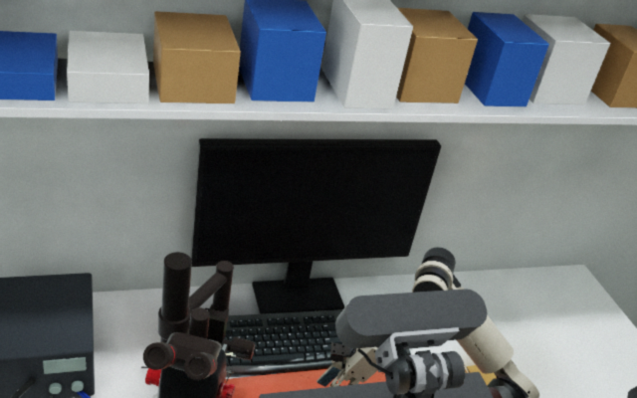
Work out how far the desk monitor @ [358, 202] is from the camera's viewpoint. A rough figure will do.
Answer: 160 centimetres
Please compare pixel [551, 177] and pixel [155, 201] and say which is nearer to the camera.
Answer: pixel [155, 201]
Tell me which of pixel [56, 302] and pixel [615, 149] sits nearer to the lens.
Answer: pixel [56, 302]
